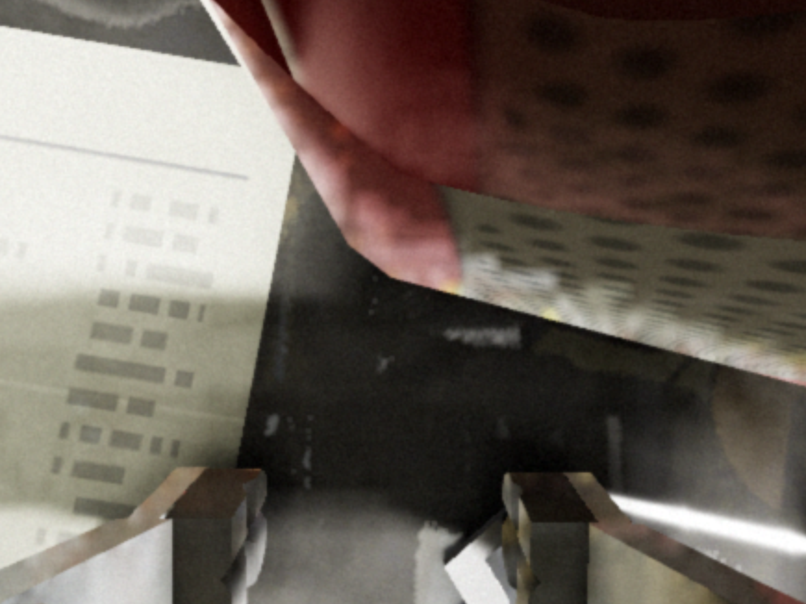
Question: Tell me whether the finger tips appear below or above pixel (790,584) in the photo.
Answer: above

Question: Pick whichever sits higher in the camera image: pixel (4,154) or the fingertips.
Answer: pixel (4,154)

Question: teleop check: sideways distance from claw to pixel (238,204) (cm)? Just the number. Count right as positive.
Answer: -2.8

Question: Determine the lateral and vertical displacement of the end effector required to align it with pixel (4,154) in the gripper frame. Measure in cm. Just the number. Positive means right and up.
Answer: -7.3, +6.4

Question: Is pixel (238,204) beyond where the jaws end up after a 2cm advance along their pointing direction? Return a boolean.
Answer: false

